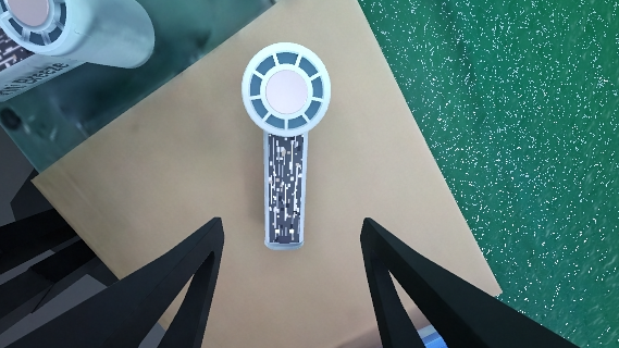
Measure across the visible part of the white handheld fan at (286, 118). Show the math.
Real size ≈ 14.1 cm
Edges: (286, 42), (286, 243)
Size in the image = 243 - 42 = 201 px
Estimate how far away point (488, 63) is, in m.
0.22
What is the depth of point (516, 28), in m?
0.21
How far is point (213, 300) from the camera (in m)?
0.23
